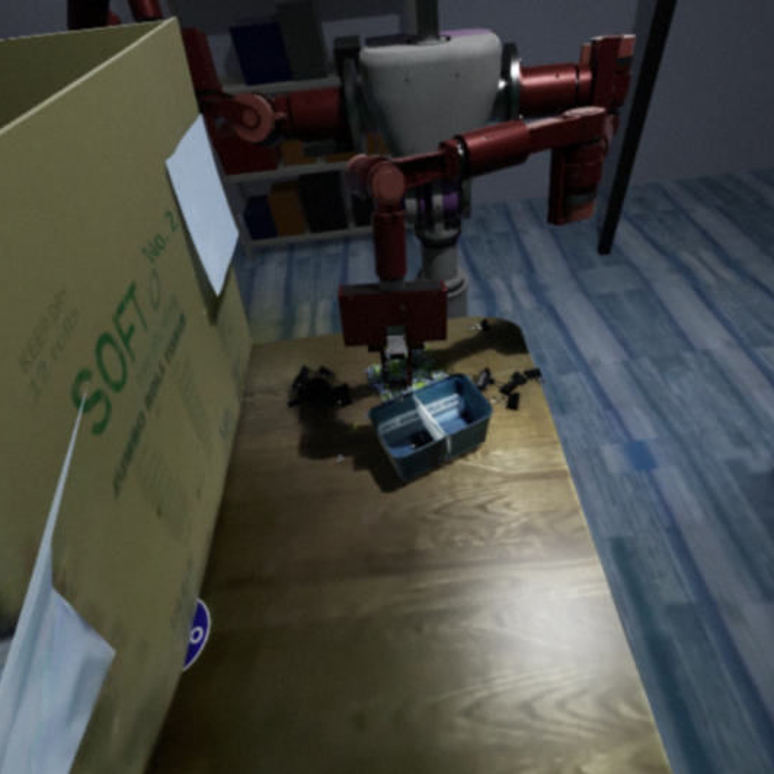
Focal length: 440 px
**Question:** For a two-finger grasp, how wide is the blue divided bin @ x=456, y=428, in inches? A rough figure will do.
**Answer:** 6

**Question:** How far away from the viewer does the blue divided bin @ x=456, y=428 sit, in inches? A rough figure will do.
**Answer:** 36

